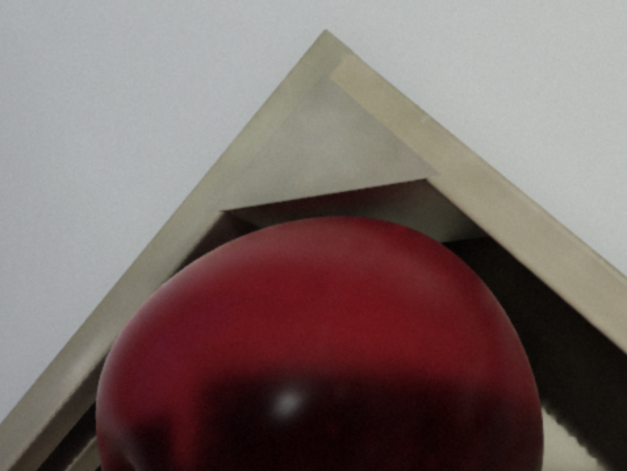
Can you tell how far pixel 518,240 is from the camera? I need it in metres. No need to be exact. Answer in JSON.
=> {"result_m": 0.15}
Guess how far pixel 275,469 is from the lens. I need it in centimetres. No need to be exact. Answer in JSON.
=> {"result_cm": 13}
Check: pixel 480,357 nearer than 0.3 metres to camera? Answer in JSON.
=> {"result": true}
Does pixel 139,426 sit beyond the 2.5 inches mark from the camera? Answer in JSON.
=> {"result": true}
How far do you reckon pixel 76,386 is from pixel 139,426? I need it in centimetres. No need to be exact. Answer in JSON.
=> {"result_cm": 5}
